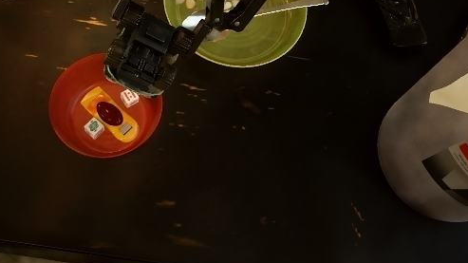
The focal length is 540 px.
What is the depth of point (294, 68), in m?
0.677
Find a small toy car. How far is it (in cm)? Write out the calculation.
Pixel: (96, 108)
Endpoints: (87, 93), (134, 137)
Apparent span = √((134 - 87)² + (137 - 93)²) = 64 px
True span ≈ 7.4 cm
Distance = focal length × true span / apparent span = 540 × 7.4 / 64 = 62.4 cm
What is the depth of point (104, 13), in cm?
67.3
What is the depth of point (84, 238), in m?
0.563
